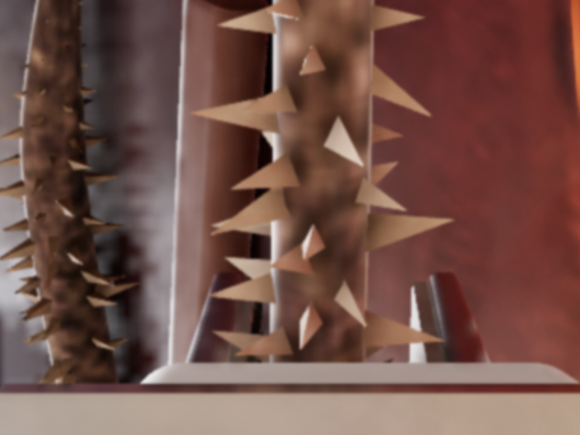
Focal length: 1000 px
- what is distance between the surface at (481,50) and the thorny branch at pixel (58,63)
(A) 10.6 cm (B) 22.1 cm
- (A)
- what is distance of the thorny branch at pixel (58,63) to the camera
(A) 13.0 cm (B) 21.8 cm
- (B)
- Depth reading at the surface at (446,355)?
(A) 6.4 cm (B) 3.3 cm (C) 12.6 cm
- (C)
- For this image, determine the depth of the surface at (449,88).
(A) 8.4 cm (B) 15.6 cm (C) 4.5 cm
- (B)
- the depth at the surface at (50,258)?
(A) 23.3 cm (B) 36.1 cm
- (A)
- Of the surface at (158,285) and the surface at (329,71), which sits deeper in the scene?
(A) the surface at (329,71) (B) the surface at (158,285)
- (B)
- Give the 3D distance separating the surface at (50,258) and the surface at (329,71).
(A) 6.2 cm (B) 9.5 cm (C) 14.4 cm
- (C)
